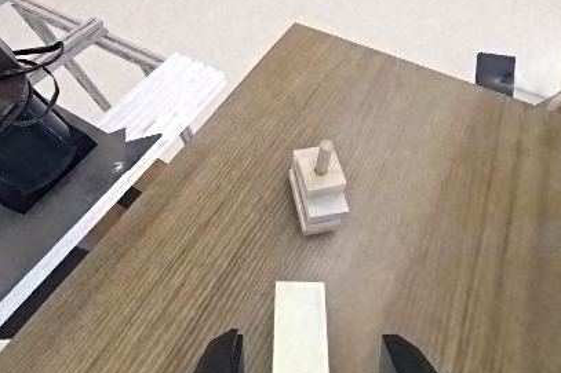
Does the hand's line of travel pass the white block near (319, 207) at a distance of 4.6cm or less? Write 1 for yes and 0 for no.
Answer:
1
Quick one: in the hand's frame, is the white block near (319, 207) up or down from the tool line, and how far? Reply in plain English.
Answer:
Move the gripper 1.7cm up.
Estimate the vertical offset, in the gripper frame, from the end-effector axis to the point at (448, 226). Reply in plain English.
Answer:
Go 1.5cm down.
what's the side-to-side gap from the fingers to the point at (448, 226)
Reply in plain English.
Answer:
Probably 13.4cm right.
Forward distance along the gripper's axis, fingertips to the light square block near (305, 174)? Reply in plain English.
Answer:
About 10.9cm, forward only.
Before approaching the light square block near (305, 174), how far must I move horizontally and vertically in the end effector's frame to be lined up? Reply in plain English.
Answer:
Shift 0.4cm right and 4.2cm up.
